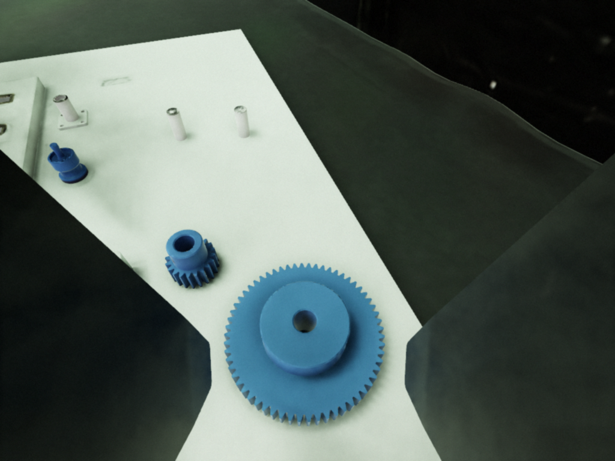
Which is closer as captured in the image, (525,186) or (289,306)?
(289,306)

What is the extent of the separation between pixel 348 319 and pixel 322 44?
0.28 m

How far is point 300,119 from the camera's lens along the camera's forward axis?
24.3cm

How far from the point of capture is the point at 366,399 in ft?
0.41

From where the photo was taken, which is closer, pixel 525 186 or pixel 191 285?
pixel 191 285

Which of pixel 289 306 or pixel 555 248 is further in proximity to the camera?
pixel 289 306

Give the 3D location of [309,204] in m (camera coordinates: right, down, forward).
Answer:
(0.001, -0.014, 0.184)

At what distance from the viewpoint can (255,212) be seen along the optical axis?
18.0 cm

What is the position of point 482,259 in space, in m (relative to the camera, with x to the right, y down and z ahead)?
(0.090, 0.015, 0.173)

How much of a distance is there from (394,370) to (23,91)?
11.38 inches

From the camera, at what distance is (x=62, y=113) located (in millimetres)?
216

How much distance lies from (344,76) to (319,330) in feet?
0.75

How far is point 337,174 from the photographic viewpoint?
208 millimetres

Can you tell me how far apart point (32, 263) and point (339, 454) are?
11.8cm

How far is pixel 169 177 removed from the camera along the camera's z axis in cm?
19.5

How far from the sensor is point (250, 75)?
26.5cm

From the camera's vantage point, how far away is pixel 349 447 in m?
0.12
